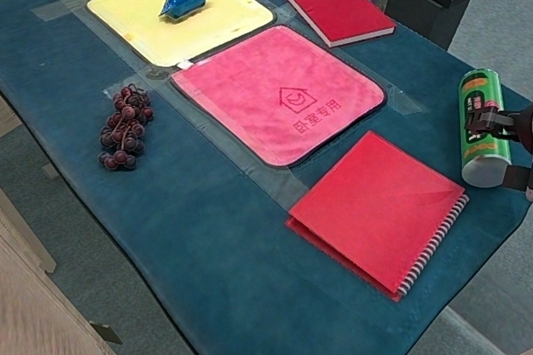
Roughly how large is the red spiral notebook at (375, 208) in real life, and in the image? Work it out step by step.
True size ≈ 18.1 cm
Edge pixels: (325, 175), (435, 249)
Apparent size = √((435 − 325)² + (249 − 175)²) = 133 px
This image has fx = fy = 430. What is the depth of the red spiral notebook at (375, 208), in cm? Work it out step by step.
Depth = focal length × true size / apparent size = 430 × 18.1 / 133 = 58.5 cm
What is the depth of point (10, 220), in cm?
107.1
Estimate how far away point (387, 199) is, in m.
0.609
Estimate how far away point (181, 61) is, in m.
0.772
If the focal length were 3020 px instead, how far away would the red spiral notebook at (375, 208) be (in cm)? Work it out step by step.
Depth = focal length × true size / apparent size = 3020 × 18.1 / 133 = 411.0 cm
